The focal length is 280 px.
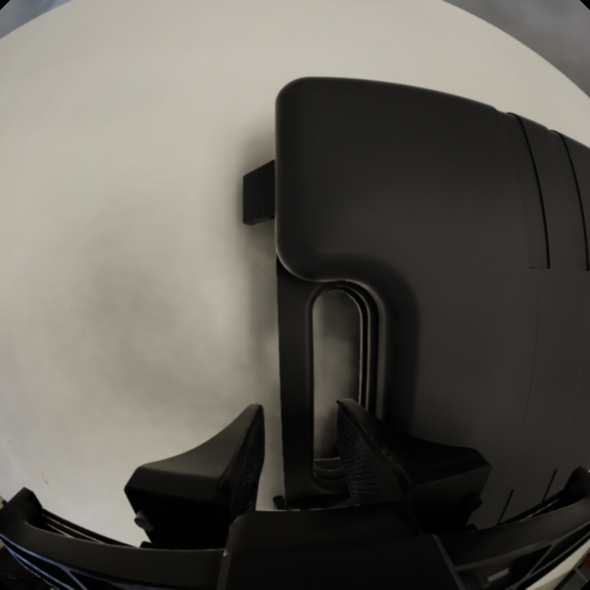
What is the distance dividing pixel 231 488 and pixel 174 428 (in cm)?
12.6

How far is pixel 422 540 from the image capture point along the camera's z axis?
0.70 inches

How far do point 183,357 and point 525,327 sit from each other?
6.55 inches

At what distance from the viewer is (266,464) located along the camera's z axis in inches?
5.82

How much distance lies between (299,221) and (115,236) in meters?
0.126

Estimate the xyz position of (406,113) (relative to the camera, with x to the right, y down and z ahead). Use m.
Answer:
(0.041, -0.068, 0.085)

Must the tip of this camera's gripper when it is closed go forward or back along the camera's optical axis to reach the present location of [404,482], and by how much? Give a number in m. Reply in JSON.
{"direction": "back", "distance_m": 0.069}

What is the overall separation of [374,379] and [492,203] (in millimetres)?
84

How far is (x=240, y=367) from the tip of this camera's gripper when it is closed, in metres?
0.048

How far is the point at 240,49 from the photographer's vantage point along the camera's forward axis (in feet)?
0.466

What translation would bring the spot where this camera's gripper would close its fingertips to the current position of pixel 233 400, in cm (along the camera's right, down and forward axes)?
(-3.7, 0.5, 3.4)

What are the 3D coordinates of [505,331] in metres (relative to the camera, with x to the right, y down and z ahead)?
(0.079, 0.014, 0.086)

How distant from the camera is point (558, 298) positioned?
8.5 centimetres

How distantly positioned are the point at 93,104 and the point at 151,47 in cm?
6.5

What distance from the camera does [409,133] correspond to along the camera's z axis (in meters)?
0.085

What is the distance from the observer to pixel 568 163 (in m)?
0.085

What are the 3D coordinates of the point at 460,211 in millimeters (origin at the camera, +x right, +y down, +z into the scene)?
(58, -29, 85)

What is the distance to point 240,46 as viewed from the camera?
0.142m

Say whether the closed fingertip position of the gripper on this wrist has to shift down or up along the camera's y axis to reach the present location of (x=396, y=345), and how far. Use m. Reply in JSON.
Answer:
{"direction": "up", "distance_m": 0.036}

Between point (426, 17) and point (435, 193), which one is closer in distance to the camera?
point (435, 193)

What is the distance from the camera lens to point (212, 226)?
0.476 ft

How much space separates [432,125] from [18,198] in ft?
0.959

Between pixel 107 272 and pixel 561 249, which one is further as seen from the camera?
pixel 107 272

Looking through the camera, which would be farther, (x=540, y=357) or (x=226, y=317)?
(x=226, y=317)

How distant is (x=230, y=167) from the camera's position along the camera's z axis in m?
0.144
